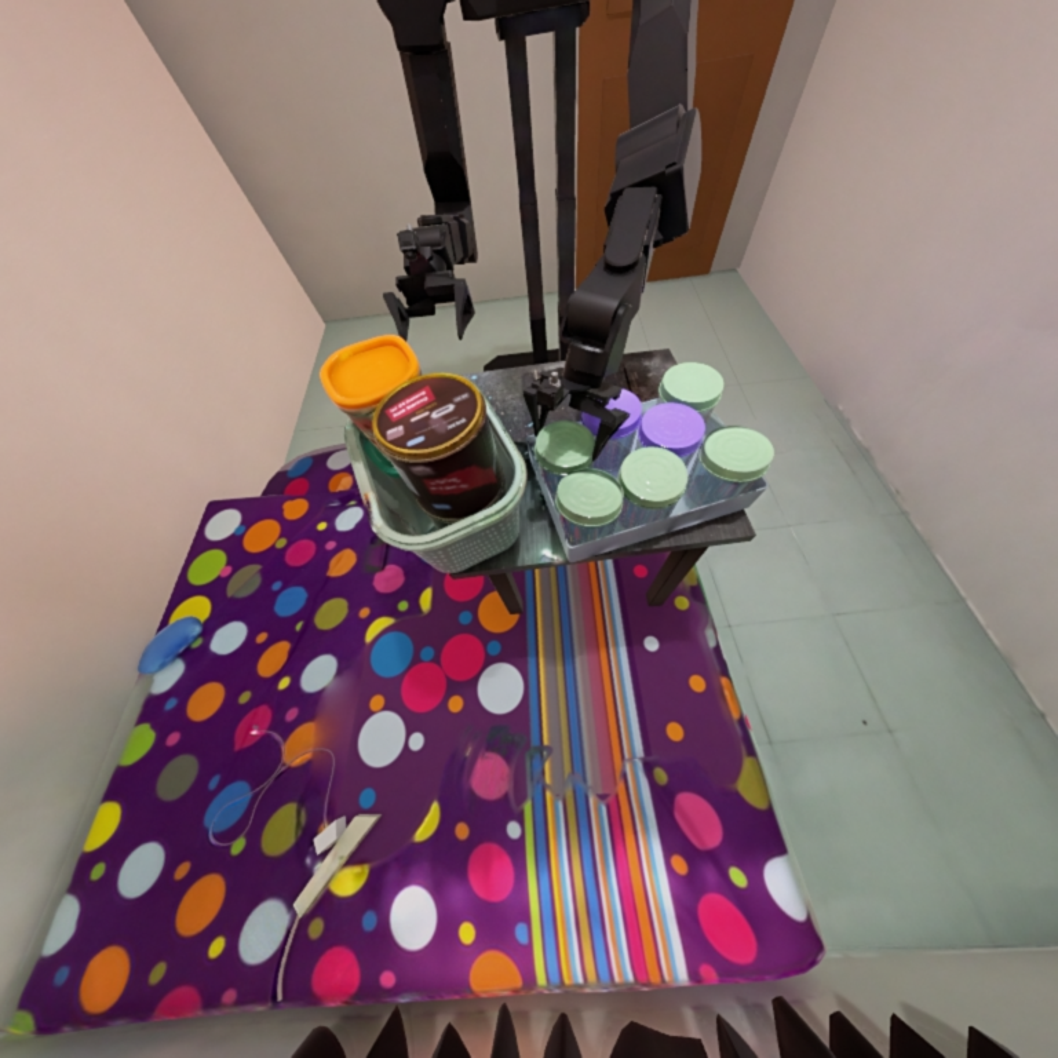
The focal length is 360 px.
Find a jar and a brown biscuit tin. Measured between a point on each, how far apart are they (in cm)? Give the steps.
Jar: at (697, 481), depth ≈ 56.1 cm
Brown biscuit tin: at (455, 492), depth ≈ 43.2 cm
Offset across the image ≈ 35.7 cm
Depth offset = 56.1 - 43.2 = 12.9 cm
Total distance = √(offset across the image² + depth offset²) = √(35.7² + 12.9²) = 38.0 cm
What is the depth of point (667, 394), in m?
0.571
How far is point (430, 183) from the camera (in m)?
0.784
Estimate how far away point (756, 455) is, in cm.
50.3
